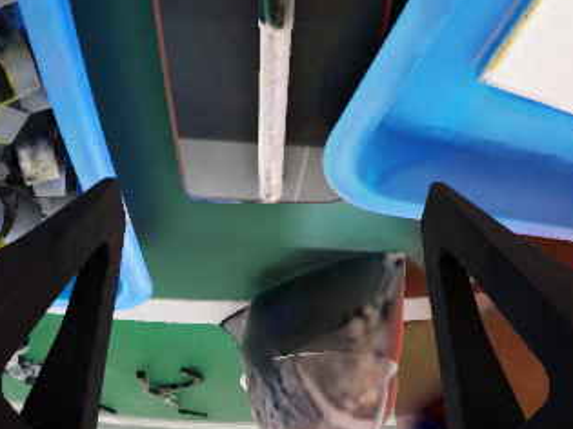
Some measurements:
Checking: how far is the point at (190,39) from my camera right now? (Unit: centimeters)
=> That's 14.5 centimeters.
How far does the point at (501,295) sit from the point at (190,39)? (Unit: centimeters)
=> ~11.3 centimeters
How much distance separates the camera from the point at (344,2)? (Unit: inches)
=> I'd estimate 5.4 inches.
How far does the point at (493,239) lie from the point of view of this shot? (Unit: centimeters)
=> I'd estimate 8.5 centimeters.
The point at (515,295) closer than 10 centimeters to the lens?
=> Yes
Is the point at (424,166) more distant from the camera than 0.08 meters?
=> Yes
